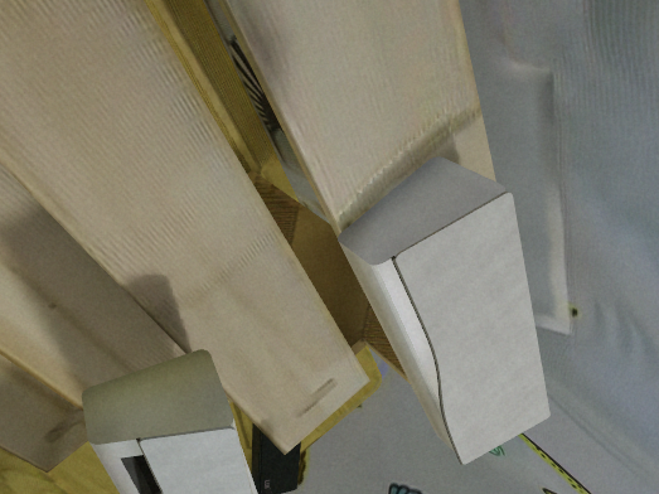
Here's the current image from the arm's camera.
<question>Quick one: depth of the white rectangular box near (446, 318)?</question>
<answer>20.8 cm</answer>
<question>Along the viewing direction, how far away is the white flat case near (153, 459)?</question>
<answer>19.4 cm</answer>
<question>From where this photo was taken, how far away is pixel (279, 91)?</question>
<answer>15.9 cm</answer>
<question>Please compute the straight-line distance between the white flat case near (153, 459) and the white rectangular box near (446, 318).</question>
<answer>11.5 cm</answer>
